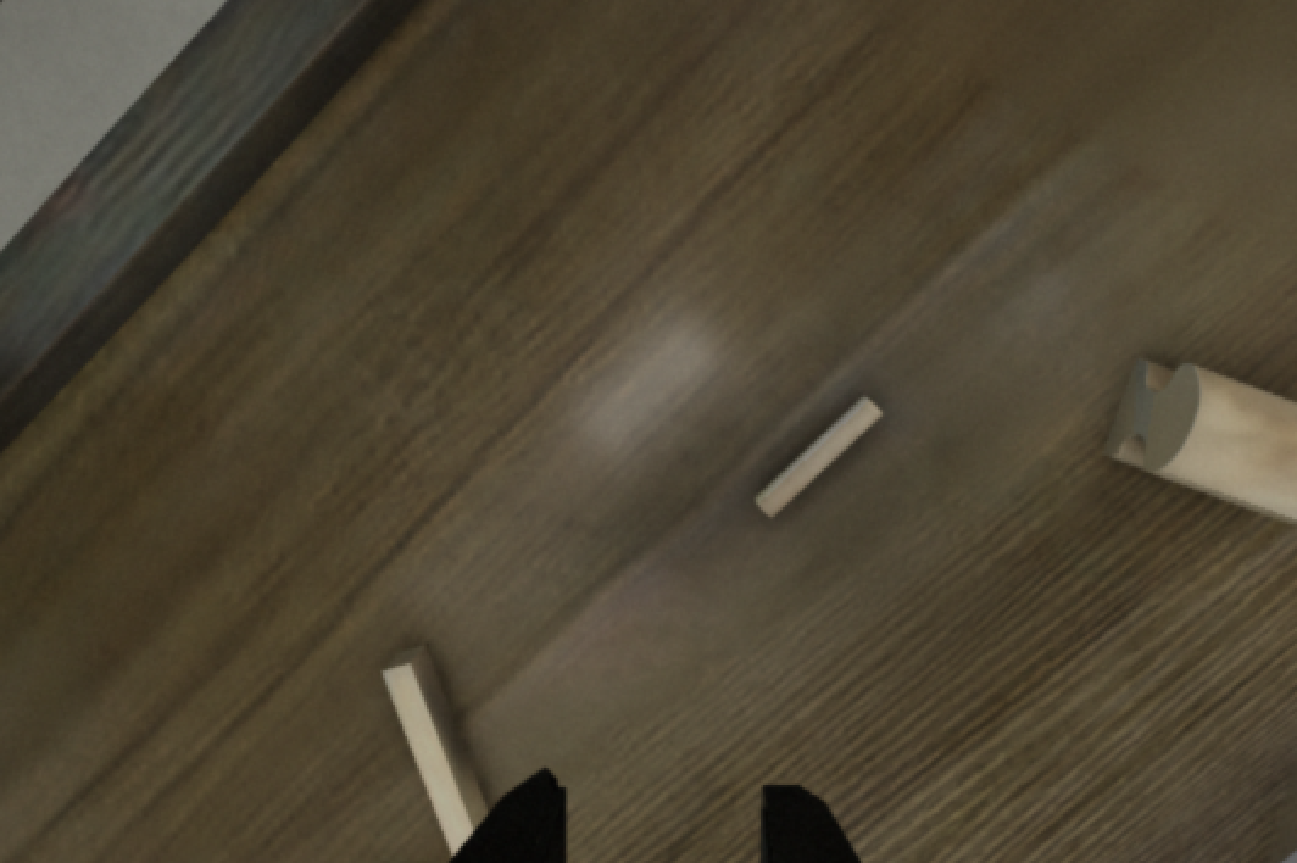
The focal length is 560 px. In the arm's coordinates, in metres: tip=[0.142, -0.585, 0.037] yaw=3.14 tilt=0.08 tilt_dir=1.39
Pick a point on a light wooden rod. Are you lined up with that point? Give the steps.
Light wooden rod: pixel (769, 498)
Going straight down, the gripper lands at: (689, 592)
Offset right in the picture: about 0.026 m
Offset up in the picture: about 0.035 m
Picture right, in the arm's axes = (cos(yaw), sin(yaw)) = (cos(3.14), sin(3.14)) = (-1.000, 0.002)
Picture up, in the arm's axes = (-sin(yaw), cos(yaw)) = (-0.002, -1.000)
Move = offset right * picture right + offset up * picture up = 0.026 * (-1.000, 0.002) + 0.035 * (-0.002, -1.000) = (-0.026, -0.035) m
New position = tip + move = (0.142, -0.585) + (-0.026, -0.035) = (0.116, -0.620) m
Length of the move = sqrt((-0.026)^2 + (-0.035)^2) = 0.044 m
Lined up (within 0.02 m)? 0.044 >= 0.02, so no
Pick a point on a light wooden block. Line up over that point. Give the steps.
Light wooden block: pixel (1281, 435)
Going straight down, the gripper lands at: (689, 592)
Offset right in the picture: about 0.161 m
Offset up in the picture: about 0.060 m
Picture right, in the arm's axes = (cos(yaw), sin(yaw)) = (cos(3.14), sin(3.14)) = (-1.000, 0.002)
Picture up, in the arm's axes = (-sin(yaw), cos(yaw)) = (-0.002, -1.000)
Move = offset right * picture right + offset up * picture up = 0.161 * (-1.000, 0.002) + 0.060 * (-0.002, -1.000) = (-0.161, -0.060) m
New position = tip + move = (0.142, -0.585) + (-0.161, -0.060) = (-0.019, -0.645) m
Length of the move = sqrt((-0.161)^2 + (-0.060)^2) = 0.172 m
Lined up to begin with (within 0.02 m)? 0.172 >= 0.02, so no
